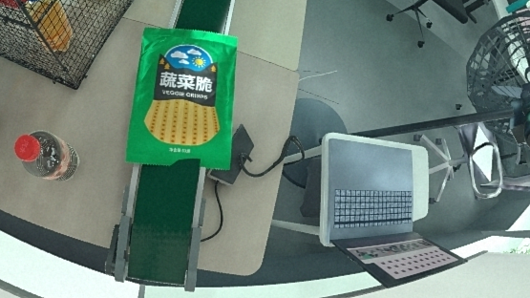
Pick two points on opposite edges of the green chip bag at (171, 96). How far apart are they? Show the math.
Physical size ≈ 14.5 cm
Edges: (133, 94), (233, 101)
Size in the image = √((233 − 133)² + (101 − 94)²) = 100 px
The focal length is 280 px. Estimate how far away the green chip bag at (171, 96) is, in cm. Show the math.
Depth = focal length × physical size ÷ size in the image = 280 × 14.5 ÷ 100 = 40.6 cm
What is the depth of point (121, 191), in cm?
41.9
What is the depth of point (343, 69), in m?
1.619
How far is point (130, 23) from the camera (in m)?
0.477
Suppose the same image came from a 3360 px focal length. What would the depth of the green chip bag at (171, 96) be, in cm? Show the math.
Depth = focal length × physical size ÷ size in the image = 3360 × 14.5 ÷ 100 = 487.2 cm
